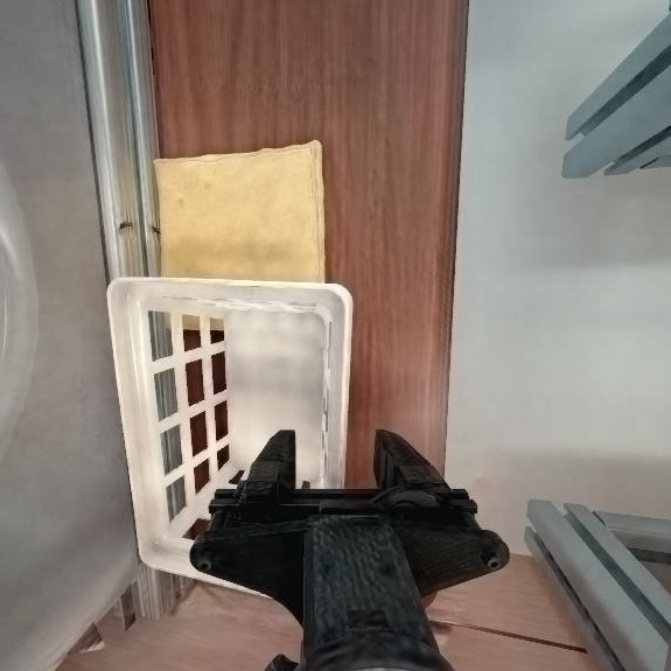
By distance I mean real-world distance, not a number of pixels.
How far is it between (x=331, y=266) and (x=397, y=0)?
5.07 inches

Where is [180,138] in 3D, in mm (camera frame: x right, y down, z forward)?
(-96, -118, 192)

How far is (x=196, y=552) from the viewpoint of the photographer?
0.092 meters

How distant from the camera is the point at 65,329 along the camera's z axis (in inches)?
5.56

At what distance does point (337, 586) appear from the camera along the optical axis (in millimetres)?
75

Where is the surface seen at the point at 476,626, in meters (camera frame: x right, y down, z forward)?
(0.087, 0.185, 0.200)

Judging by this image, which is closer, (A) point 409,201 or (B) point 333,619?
(B) point 333,619

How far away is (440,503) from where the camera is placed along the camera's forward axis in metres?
0.110

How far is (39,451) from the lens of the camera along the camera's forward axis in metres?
0.127

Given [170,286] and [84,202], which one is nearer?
[170,286]

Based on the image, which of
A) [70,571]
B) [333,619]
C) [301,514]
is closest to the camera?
[333,619]

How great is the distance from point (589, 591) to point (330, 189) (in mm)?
262

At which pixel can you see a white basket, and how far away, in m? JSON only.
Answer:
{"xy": [308, 381], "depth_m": 0.186}

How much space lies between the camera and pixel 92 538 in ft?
0.495

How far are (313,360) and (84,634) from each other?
0.186 metres

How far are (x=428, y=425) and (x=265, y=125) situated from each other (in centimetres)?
19.4

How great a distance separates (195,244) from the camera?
18.9 cm

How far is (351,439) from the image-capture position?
194 millimetres
